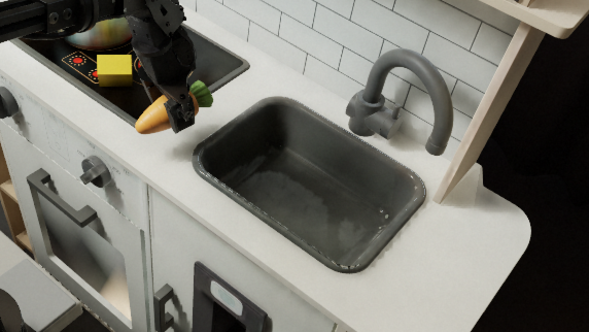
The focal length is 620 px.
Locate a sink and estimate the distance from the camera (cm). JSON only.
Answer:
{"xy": [313, 207], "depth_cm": 75.3}

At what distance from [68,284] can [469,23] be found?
2.699ft

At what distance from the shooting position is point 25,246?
1186 mm

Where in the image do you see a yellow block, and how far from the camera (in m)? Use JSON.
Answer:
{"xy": [116, 64], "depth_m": 0.744}

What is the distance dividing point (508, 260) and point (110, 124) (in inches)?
18.58

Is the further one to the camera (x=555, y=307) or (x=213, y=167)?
(x=555, y=307)

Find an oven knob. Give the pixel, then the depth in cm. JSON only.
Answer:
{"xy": [94, 167], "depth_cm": 73.4}

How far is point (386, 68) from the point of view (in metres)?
0.69

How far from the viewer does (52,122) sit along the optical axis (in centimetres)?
77.6

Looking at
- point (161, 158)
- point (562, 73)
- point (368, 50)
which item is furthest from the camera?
point (562, 73)

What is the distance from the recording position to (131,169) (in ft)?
2.25

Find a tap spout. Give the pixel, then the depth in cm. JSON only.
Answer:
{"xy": [432, 87], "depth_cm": 63.8}

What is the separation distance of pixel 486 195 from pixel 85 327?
0.78m

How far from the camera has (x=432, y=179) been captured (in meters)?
0.73

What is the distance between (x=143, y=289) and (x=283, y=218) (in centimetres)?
27.8

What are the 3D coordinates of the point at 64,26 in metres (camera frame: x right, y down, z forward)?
(-0.178, -0.108, 0.479)

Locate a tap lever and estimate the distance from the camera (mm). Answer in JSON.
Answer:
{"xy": [387, 127], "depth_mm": 734}

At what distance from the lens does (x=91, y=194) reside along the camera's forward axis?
82.0cm

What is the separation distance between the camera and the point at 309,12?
77.4cm

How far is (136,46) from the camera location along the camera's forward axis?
59.6 centimetres

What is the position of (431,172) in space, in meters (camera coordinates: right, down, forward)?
(0.164, 0.008, 0.739)

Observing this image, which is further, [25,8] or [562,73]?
[562,73]
